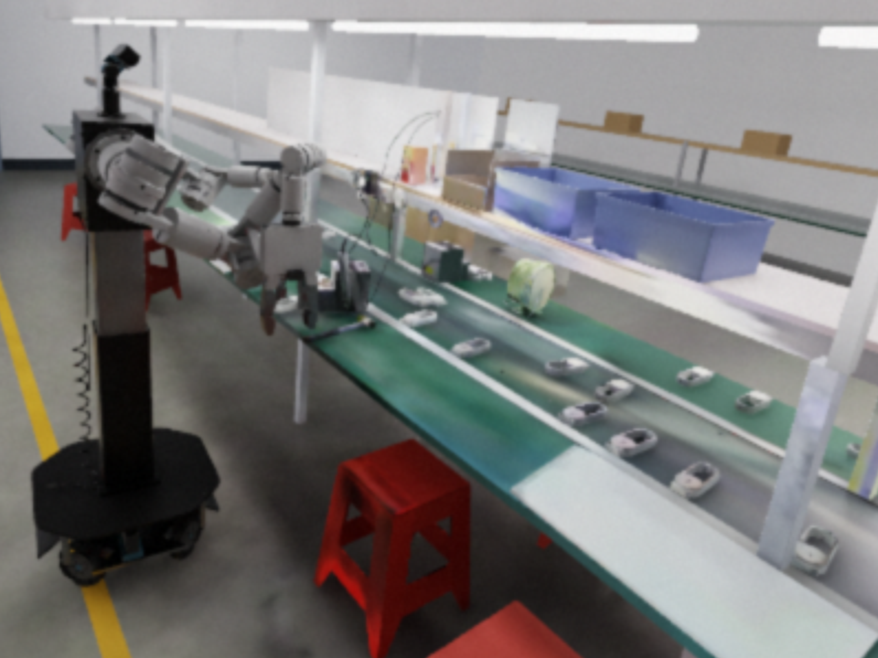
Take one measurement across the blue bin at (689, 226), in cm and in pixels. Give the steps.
Actual span ≈ 38.4 cm
Edge pixels: (596, 217), (760, 256)
Span in pixels = √((760 − 596)² + (256 − 217)²) = 169 px
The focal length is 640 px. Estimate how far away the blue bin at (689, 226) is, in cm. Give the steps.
Depth = focal length × actual span / span in pixels = 640 × 38.4 / 169 = 145.4 cm
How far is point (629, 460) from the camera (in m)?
1.57
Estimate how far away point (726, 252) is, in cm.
139.7
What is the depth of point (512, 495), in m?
1.38
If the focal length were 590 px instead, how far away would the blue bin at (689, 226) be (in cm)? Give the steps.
Depth = focal length × actual span / span in pixels = 590 × 38.4 / 169 = 134.1 cm
